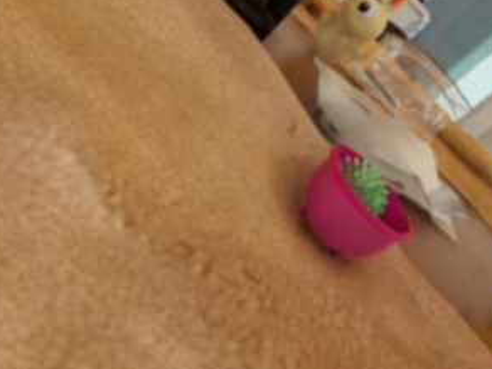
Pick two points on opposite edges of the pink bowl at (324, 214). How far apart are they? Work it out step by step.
True size ≈ 5.2 cm
Opposite edges: (318, 164), (382, 252)
Size in the image = √((382 - 318)² + (252 - 164)²) = 109 px
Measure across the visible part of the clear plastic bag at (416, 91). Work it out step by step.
True size ≈ 12.9 cm
Opposite edges: (375, 50), (447, 122)
Size in the image = √((447 - 375)² + (122 - 50)²) = 102 px
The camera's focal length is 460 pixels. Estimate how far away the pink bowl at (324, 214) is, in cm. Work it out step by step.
Distance from the camera = focal length · true size / size in the image = 460 · 5.2 / 109 = 21.9 cm
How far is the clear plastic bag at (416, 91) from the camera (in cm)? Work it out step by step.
Distance from the camera = focal length · true size / size in the image = 460 · 12.9 / 102 = 58.2 cm
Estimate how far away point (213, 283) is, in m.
0.15
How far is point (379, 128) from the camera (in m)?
0.41
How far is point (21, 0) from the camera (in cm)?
17.6
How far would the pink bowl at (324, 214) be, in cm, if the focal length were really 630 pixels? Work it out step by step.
Distance from the camera = focal length · true size / size in the image = 630 · 5.2 / 109 = 30.1 cm
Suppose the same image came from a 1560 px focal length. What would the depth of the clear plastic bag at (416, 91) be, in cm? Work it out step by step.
Distance from the camera = focal length · true size / size in the image = 1560 · 12.9 / 102 = 197.3 cm
